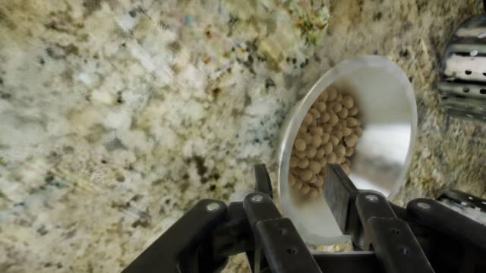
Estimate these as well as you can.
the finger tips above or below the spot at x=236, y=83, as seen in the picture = below
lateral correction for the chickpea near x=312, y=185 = right
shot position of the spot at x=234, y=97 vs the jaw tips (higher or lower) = higher
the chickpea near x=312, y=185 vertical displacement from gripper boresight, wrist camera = down 38 mm
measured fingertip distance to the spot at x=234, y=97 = 71 mm
